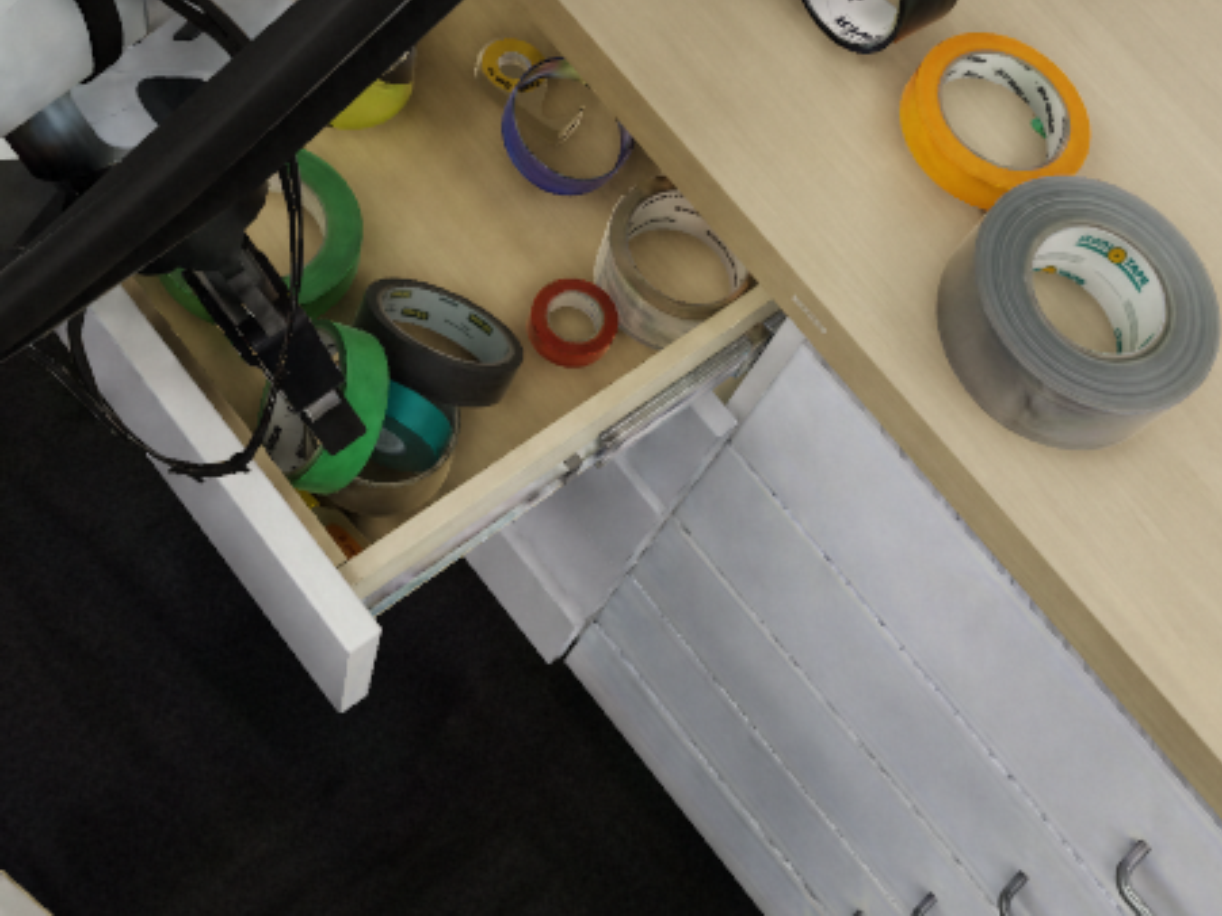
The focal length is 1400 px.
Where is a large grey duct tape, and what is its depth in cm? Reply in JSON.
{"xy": [1028, 399], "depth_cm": 70.3}
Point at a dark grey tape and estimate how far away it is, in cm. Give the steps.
Position in the image: (451, 318)
Opposite edges: (360, 304), (511, 380)
Apparent size = √((511 - 360)² + (380 - 304)²) = 169 px
Physical size ≈ 9.2 cm
Distance = focal length · physical size / apparent size = 1400 · 9.2 / 169 = 76.2 cm
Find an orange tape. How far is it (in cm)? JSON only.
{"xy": [1060, 123], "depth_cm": 80.5}
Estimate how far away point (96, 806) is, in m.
1.342
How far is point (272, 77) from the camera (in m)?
0.103
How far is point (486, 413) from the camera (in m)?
0.825
